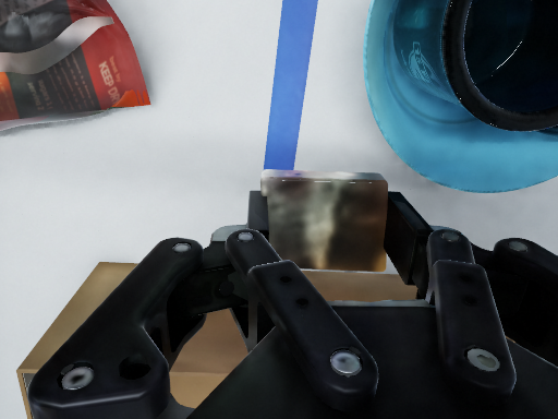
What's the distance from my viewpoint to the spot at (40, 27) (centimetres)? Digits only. 21.4
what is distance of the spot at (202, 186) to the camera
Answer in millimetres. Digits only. 318
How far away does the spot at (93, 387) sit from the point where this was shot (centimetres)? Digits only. 7.0
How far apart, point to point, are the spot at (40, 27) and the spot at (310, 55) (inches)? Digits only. 6.5
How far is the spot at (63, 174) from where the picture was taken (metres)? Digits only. 0.309
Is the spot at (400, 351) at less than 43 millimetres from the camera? no
